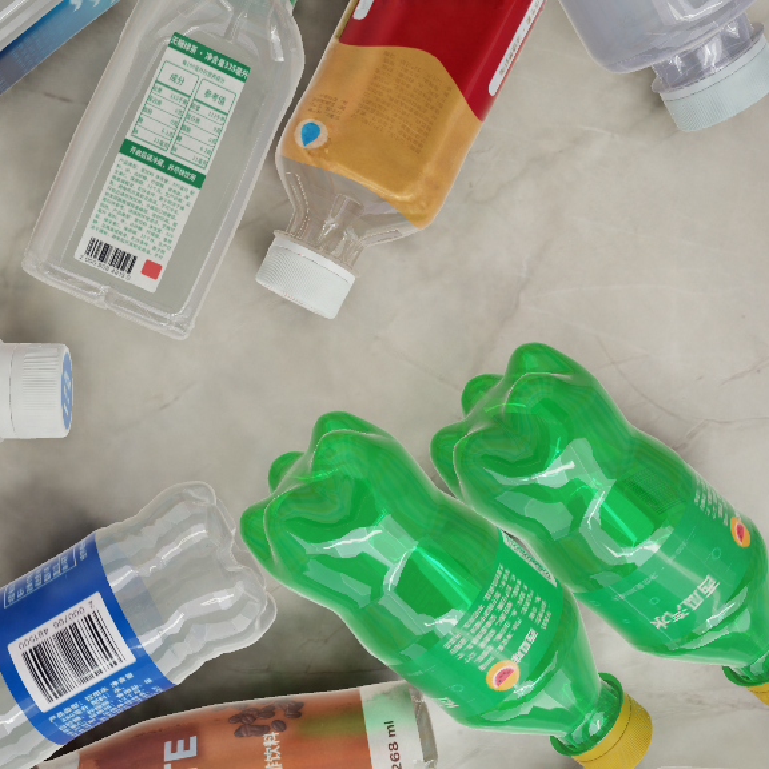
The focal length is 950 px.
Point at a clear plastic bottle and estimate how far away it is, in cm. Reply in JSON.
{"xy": [148, 222], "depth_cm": 28.5}
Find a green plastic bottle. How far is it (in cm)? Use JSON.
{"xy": [640, 505], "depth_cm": 30.7}
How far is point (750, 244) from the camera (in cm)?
36.8
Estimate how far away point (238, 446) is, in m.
0.352
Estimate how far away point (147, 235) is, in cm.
28.5
